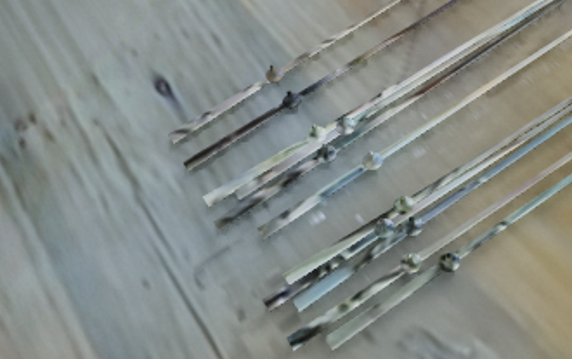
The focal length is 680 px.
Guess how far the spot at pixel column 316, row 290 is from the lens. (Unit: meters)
Approximately 0.186 meters.

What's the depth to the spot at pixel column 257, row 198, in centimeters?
Approximately 20.6 centimeters.

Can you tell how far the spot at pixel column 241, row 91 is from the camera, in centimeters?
Looks like 23.0 centimeters.

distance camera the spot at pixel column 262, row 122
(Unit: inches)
Roughly 8.7 inches from the viewpoint.

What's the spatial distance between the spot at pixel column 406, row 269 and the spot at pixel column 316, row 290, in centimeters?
About 2.6 centimeters, straight-line.

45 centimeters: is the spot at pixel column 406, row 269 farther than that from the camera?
Nope

